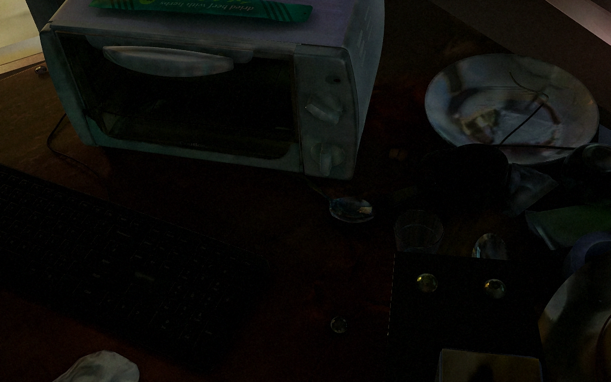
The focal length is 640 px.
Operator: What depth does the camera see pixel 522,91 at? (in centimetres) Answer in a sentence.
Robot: In camera coordinates, pixel 522,91 has a depth of 89.4 cm.
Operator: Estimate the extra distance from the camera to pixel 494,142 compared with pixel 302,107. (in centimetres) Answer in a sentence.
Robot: Measured from the camera, pixel 494,142 sits behind pixel 302,107 by 12.4 cm.
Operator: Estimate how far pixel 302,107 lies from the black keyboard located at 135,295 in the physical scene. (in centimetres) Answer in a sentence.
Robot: Measured point to point, the black keyboard located at 135,295 and pixel 302,107 are 27.4 cm apart.
